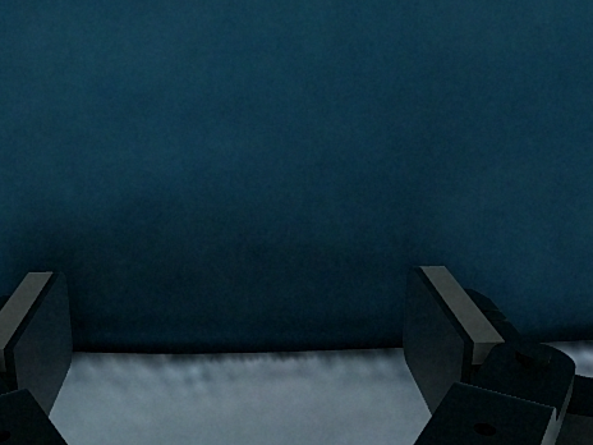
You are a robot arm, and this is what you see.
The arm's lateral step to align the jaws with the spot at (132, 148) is 2.2 cm to the left.
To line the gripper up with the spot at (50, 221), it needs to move 4.1 cm to the left.
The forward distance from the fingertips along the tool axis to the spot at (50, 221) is 0.7 cm.
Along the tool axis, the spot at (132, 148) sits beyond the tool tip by 0.7 cm.
